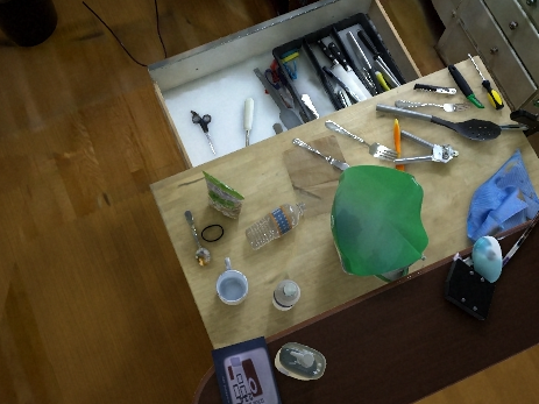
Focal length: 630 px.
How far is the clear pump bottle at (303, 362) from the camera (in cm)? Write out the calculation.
Real size ≈ 10.2 cm
Opposite edges: (277, 354), (324, 370)
Size in pixels = sqrt((324 - 277)^2 + (370 - 354)^2) = 50 px
Distance from the camera = focal length * real size / size in pixels = 630 * 10.2 / 50 = 128.5 cm
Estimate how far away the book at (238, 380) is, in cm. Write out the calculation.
Real size ≈ 13.0 cm
Opposite edges: (219, 386), (273, 372)
Size in pixels = sqrt((273 - 219)^2 + (386 - 372)^2) = 56 px
Distance from the camera = focal length * real size / size in pixels = 630 * 13.0 / 56 = 146.2 cm
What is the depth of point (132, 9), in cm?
294.6
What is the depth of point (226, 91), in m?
2.052
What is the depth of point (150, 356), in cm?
249.5
